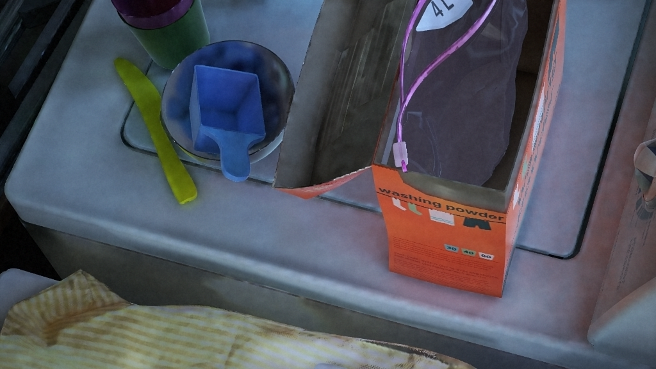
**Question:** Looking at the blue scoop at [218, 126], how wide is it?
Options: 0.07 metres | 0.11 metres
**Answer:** 0.07 metres

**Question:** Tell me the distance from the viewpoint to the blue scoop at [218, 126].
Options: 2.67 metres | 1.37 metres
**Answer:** 1.37 metres

